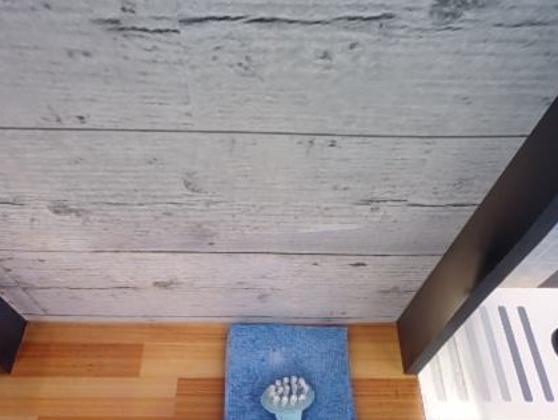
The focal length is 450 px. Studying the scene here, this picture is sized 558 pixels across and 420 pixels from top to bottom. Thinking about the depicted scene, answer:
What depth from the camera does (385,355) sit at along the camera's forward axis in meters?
0.374

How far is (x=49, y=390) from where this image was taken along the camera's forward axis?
1.123 feet

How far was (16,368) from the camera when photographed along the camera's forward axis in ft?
1.151

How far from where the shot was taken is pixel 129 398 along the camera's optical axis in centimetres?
34.2

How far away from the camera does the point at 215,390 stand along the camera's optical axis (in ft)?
1.145

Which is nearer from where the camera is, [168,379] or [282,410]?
[282,410]

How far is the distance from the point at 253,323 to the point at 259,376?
0.050 metres

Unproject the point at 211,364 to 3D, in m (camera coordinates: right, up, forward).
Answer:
(-0.056, -0.129, 0.361)

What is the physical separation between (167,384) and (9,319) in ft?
0.443

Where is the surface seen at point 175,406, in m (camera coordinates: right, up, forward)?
(-0.082, -0.155, 0.340)

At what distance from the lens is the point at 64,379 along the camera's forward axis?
348 mm

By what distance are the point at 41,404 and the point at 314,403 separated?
0.212 m

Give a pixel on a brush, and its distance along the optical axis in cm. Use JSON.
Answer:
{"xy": [288, 415], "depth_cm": 32.1}

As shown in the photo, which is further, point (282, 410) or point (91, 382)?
point (91, 382)

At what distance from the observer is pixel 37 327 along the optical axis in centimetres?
37.2

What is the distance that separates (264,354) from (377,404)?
99mm

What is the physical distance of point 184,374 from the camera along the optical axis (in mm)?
355

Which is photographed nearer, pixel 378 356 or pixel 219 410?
pixel 219 410
